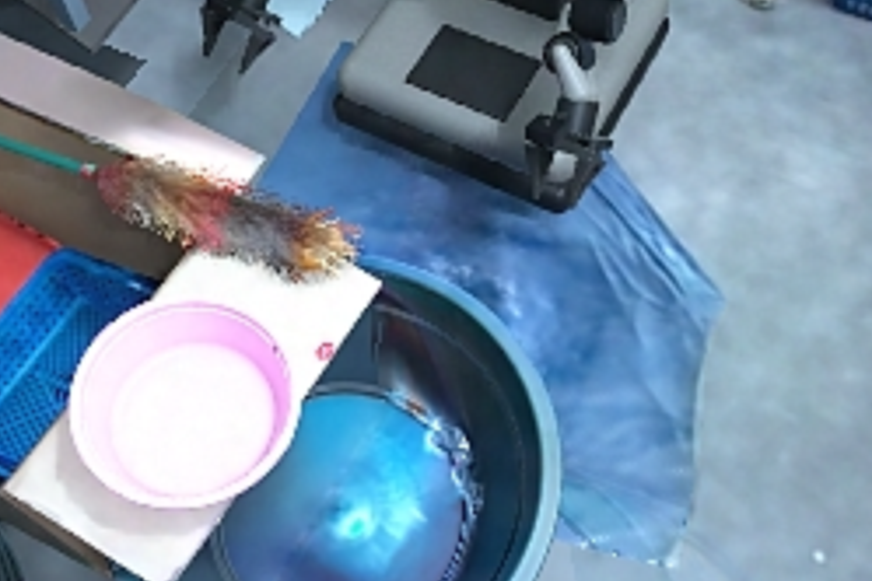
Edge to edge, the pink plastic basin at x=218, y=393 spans 24.7 cm.
